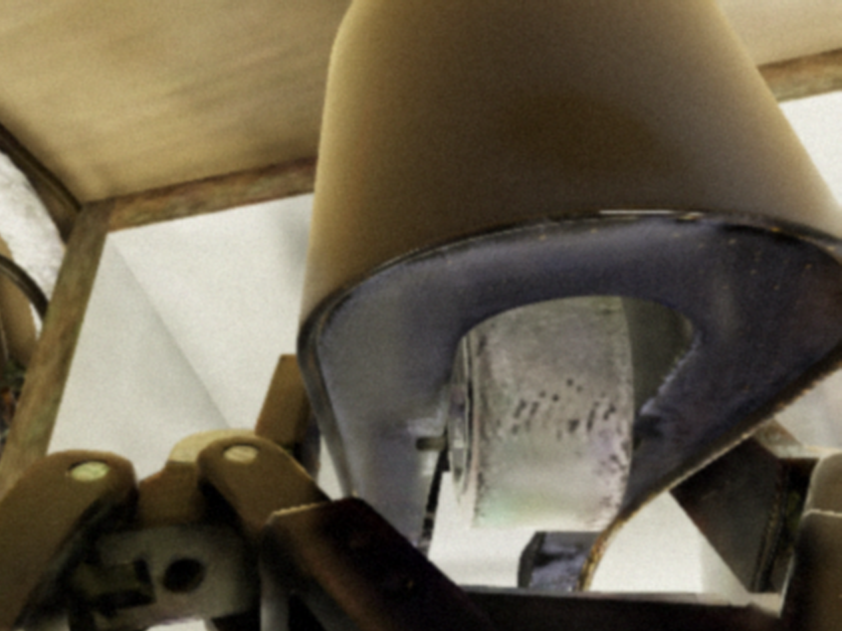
The gap between the jaw tips and the looped black cords seen at [32, 287] is about 15 cm.
